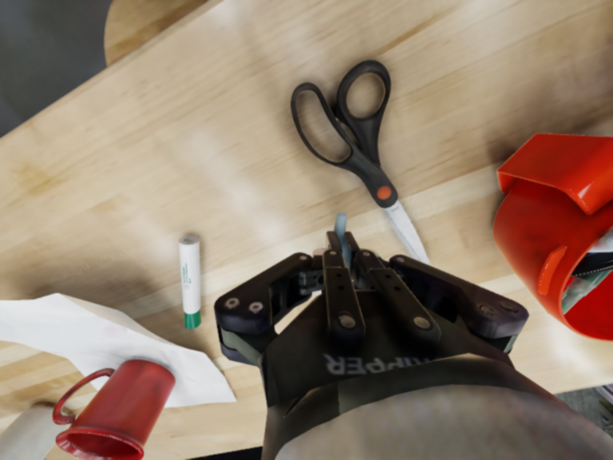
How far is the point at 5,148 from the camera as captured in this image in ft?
0.565

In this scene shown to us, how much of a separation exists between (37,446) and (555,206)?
0.689 meters

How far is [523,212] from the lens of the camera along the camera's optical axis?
15.7 centimetres

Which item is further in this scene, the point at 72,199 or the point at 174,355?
the point at 174,355

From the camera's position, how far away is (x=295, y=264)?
0.371 feet

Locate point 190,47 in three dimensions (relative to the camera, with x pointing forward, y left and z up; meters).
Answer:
(0.142, 0.078, 0.123)

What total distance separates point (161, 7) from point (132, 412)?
61.2cm

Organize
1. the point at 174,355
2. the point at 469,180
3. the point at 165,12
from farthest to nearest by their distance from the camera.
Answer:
1. the point at 165,12
2. the point at 174,355
3. the point at 469,180

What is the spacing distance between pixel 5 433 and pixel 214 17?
617 mm

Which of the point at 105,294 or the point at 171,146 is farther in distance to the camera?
the point at 105,294

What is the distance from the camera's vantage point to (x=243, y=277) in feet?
0.757

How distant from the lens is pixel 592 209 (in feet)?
0.374

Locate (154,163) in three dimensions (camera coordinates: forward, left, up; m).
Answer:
(0.177, 0.128, 0.056)

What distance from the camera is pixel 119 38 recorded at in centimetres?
38.3

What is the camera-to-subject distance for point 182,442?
16.60 inches

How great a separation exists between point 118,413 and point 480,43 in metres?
0.480

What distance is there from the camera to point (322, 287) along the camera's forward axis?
12.6 cm
